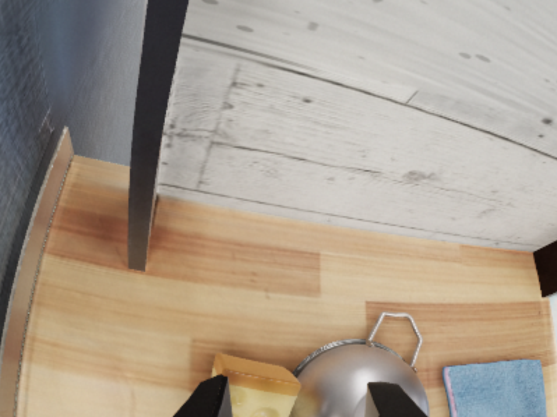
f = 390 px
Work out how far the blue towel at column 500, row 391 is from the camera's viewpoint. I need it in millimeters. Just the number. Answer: 224
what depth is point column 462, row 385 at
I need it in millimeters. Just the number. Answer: 218
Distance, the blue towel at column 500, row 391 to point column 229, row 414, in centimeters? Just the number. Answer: 20
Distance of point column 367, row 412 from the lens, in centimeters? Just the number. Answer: 13
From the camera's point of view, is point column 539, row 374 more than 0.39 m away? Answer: no
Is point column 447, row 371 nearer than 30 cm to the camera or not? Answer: yes
